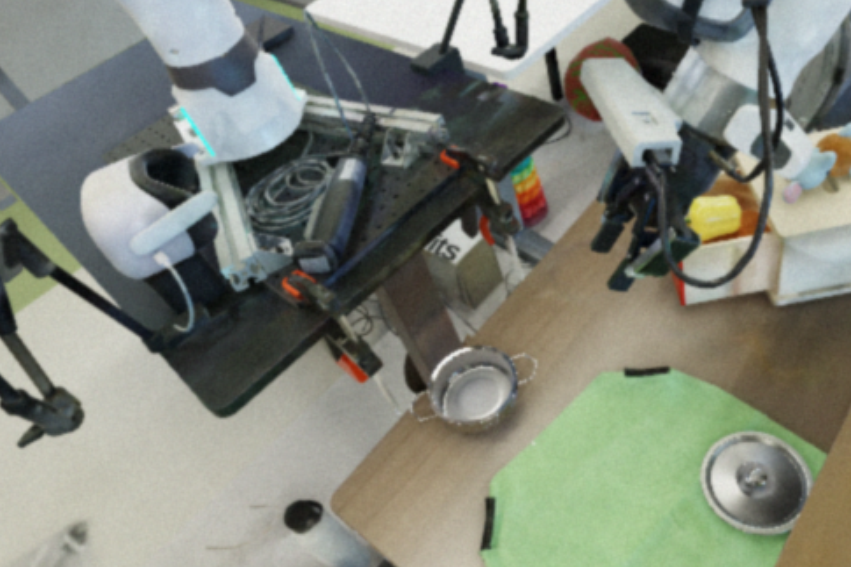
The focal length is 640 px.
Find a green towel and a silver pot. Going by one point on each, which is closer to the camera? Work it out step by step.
Green towel: pixel (588, 506), depth ≈ 61.1 cm
Silver pot: pixel (467, 399), depth ≈ 71.9 cm
Depths: 61.1 < 71.9
Answer: green towel
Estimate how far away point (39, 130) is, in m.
1.219
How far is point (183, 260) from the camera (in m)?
0.754
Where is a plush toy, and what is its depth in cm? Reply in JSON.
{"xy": [844, 153], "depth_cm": 66.6}
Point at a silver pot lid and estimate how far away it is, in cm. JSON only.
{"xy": [739, 488], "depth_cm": 58.9}
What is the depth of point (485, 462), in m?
0.665
